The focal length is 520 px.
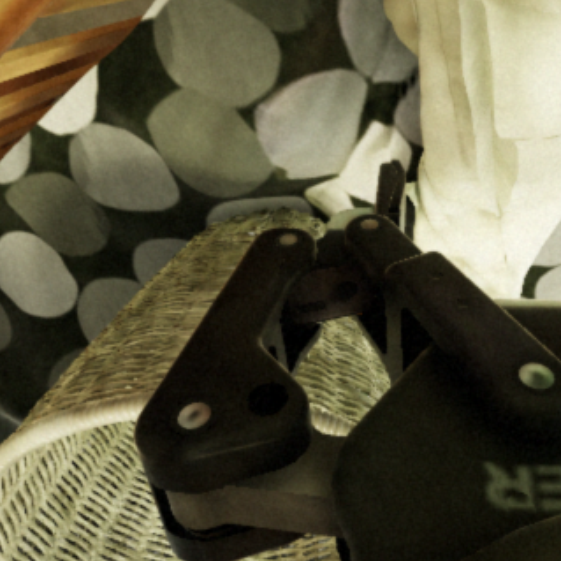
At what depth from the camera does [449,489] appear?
6.9 cm

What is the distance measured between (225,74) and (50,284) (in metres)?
0.35

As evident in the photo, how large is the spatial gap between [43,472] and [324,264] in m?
0.37

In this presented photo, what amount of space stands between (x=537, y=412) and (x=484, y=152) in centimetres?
26.4

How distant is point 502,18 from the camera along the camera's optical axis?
0.690 feet

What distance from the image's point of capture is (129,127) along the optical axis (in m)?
0.44

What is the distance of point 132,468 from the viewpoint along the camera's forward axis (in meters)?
0.51

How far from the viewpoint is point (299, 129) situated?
1.288 feet

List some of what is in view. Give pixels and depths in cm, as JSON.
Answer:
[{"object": "wicker basket", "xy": [145, 322], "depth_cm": 35.0}]

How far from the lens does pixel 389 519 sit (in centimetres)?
6.8

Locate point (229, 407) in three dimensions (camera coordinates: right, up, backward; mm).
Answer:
(-6, -17, -84)

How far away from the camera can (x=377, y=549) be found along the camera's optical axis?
6.7cm

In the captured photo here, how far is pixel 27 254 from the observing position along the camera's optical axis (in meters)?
0.62

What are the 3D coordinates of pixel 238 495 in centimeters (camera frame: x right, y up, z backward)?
(-0.4, -2.9, -8.4)
